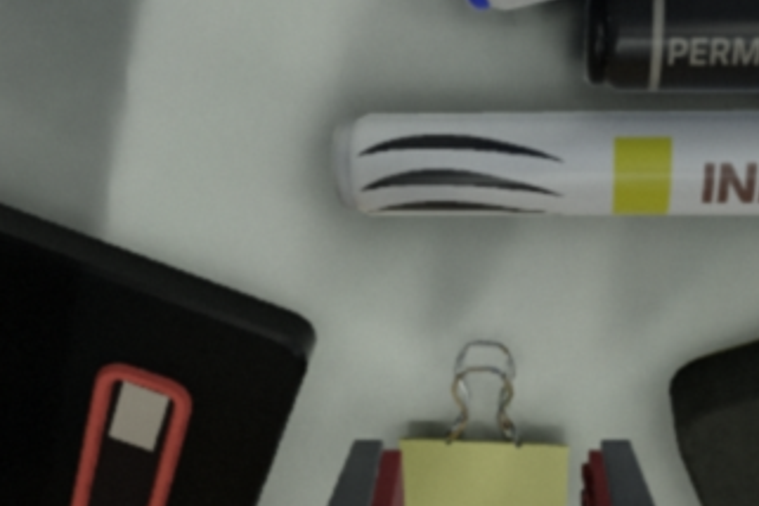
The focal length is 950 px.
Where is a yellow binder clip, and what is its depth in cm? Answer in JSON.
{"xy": [471, 483], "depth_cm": 21.4}
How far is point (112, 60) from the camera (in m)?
0.17
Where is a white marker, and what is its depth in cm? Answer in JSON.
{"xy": [615, 145], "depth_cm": 16.0}
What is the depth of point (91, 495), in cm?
22.2
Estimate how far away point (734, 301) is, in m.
0.20
